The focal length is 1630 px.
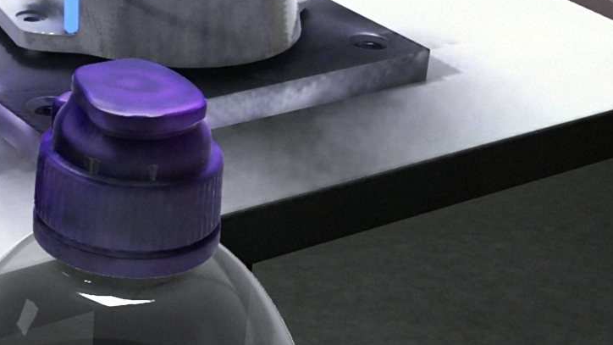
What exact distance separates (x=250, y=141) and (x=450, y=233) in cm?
158.9

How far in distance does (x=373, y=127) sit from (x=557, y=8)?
0.805 ft

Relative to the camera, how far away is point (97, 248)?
0.27 metres

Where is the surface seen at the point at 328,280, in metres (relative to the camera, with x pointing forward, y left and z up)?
(2.214, -0.030, -0.146)

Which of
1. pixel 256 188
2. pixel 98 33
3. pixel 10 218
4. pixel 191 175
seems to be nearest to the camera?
pixel 191 175

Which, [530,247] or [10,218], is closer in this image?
[10,218]

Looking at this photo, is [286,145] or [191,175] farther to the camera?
[286,145]

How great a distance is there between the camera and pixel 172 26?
2.662 feet

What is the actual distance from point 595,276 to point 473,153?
1515mm

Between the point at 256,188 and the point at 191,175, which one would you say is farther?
the point at 256,188

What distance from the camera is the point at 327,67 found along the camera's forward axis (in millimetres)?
859

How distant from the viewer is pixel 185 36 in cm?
81.3

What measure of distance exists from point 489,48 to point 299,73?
0.16 m

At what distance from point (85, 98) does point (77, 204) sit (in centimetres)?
1.7

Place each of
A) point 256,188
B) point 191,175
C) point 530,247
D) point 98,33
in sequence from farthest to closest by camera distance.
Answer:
point 530,247
point 98,33
point 256,188
point 191,175

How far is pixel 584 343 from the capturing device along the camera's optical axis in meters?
2.14

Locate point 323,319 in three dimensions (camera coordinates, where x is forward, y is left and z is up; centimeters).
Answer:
(211.8, -2.1, -19.2)

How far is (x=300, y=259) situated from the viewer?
7.404 feet

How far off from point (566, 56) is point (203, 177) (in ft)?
2.35

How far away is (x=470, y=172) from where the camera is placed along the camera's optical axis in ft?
2.75

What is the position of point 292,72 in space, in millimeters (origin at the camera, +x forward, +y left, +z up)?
(848, 7, 52)

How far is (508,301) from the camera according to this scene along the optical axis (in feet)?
7.27

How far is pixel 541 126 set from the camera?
0.86m
